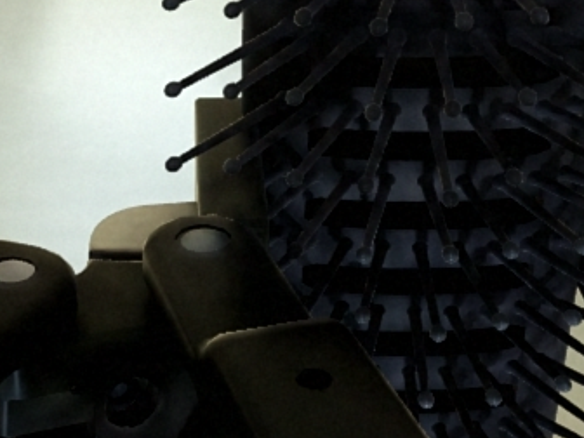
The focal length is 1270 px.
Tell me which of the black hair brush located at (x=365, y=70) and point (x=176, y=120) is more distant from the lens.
point (x=176, y=120)
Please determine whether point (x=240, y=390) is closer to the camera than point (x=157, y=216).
yes
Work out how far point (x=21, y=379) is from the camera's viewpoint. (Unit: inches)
4.6
